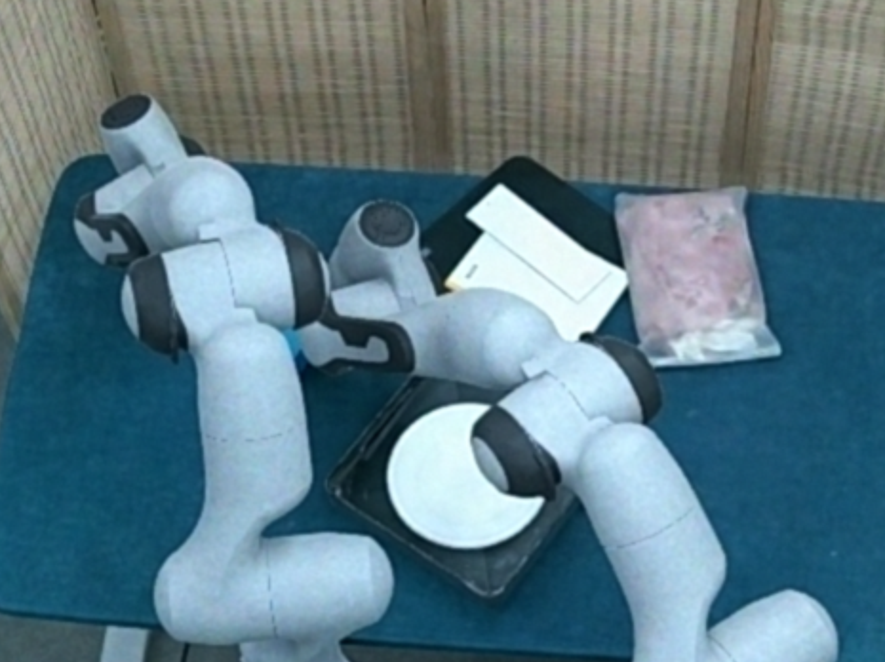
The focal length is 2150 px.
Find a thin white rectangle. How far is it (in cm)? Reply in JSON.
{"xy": [518, 225], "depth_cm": 296.2}
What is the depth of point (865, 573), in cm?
272.0
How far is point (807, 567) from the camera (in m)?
2.724
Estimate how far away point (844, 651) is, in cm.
266.9
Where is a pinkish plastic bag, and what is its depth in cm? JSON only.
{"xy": [708, 292], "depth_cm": 289.3}
